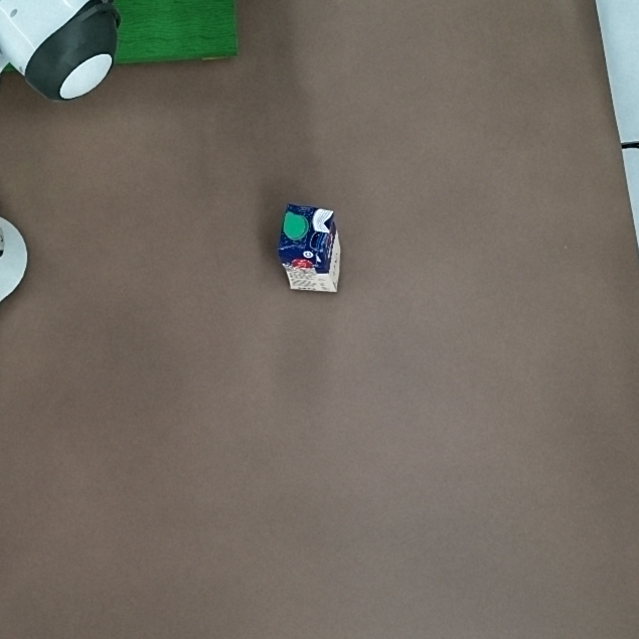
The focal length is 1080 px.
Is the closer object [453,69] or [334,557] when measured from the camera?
[334,557]

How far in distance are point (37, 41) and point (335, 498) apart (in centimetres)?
82.9

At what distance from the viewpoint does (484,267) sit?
169.3cm

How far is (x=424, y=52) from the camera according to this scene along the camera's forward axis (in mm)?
1746

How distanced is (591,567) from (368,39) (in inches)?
35.34

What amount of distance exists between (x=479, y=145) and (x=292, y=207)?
38.5 centimetres

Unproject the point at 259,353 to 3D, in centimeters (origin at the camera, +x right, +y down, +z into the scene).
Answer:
(-9.3, 5.3, 166.8)

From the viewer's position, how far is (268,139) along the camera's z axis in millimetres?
1721

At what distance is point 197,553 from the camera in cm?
162.0

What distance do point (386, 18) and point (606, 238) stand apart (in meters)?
0.504

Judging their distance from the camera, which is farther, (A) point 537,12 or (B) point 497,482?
(A) point 537,12

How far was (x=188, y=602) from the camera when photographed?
1.610 meters

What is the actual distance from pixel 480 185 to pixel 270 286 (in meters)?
0.371

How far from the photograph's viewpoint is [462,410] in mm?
1658

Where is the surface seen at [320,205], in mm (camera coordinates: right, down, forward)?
(2, -180, 1705)

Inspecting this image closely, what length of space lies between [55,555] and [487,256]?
0.802 m

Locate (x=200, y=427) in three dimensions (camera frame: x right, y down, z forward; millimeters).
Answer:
(-181, 164, 1649)

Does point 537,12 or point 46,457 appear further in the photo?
point 537,12

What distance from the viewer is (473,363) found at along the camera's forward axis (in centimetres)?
166.9

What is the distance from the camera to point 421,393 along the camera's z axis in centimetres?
166.1

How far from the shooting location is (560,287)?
1689mm
